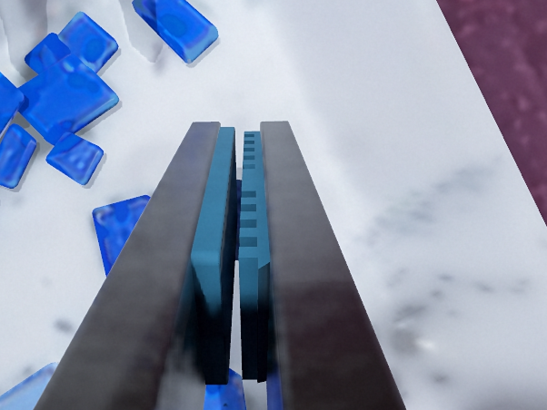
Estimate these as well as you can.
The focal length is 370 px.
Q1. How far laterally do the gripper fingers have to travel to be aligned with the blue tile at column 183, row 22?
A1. Left: 1.4cm

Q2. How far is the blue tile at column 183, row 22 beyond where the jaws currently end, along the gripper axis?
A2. Roughly 2.9cm

